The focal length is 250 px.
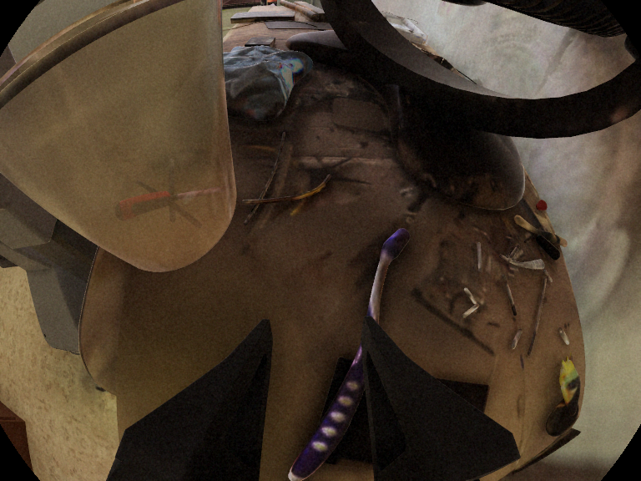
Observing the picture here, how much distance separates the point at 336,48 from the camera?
0.302m

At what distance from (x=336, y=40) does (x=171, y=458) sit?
0.466m

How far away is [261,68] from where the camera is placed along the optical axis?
0.232 m

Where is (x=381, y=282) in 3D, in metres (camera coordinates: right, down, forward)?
(0.041, 0.029, 0.169)

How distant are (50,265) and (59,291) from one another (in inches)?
2.91

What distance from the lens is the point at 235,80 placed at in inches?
8.95

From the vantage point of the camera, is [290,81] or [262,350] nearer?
[262,350]

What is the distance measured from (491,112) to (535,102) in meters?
0.048

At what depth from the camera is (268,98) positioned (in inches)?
9.06

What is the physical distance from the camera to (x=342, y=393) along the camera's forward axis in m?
0.128

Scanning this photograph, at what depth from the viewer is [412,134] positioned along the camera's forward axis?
22.0 cm

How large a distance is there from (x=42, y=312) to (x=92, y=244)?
368 mm

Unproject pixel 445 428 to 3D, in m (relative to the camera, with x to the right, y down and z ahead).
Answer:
(0.026, 0.039, 0.038)

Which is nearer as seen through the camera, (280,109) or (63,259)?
(280,109)

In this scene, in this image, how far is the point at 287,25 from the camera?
0.428 metres

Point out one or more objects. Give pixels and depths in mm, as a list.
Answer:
- black fan (466, 123): 209 mm
- translucent beige tub (129, 164): 73 mm
- light blue cloth (246, 79): 223 mm

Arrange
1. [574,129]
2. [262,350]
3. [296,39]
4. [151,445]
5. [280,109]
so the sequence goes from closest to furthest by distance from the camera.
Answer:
[151,445], [262,350], [574,129], [280,109], [296,39]

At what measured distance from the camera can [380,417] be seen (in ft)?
0.251
